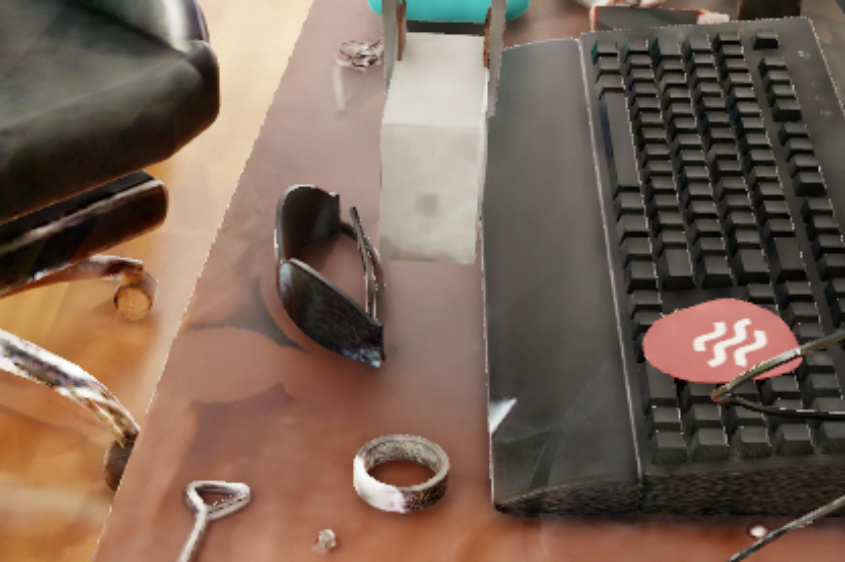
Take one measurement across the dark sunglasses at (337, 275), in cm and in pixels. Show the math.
Actual size ~ 6.0 cm
Edges: (276, 275), (383, 275)
Size in the image = 383 - 276 = 107 px
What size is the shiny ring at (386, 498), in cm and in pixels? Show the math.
Actual size ~ 4.4 cm
Edges: (353, 472), (448, 472)
Size in the image = 448 - 353 = 95 px
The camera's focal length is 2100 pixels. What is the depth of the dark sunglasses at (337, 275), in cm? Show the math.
Distance = focal length * actual size / size in the image = 2100 * 6.0 / 107 = 117.8 cm
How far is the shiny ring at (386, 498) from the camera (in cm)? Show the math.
Distance = focal length * actual size / size in the image = 2100 * 4.4 / 95 = 97.3 cm
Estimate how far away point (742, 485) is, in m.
0.957
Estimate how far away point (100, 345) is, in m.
2.394
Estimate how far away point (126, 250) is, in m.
2.574
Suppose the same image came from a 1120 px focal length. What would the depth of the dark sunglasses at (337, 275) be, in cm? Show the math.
Distance = focal length * actual size / size in the image = 1120 * 6.0 / 107 = 62.8 cm
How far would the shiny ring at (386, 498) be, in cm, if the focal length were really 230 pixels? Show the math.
Distance = focal length * actual size / size in the image = 230 * 4.4 / 95 = 10.7 cm
